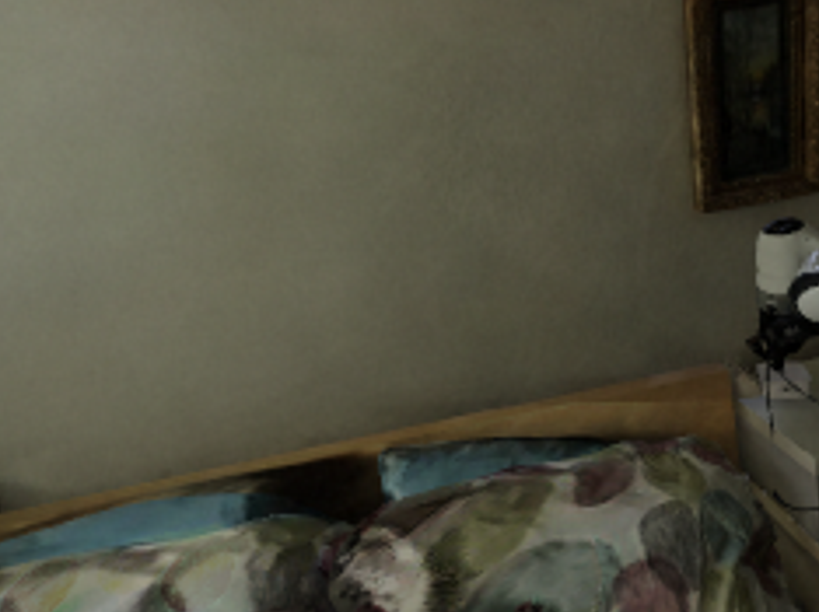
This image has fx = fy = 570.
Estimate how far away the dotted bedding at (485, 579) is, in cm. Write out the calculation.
Actual size ≈ 73.9 cm
Endpoints: (329, 596), (748, 552)
Apparent size = √((748 − 329)² + (596 − 552)²) = 421 px
Distance = focal length × actual size / apparent size = 570 × 73.9 / 421 = 100.1 cm
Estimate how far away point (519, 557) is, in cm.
99.0
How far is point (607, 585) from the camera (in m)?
0.935
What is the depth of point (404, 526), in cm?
104.7
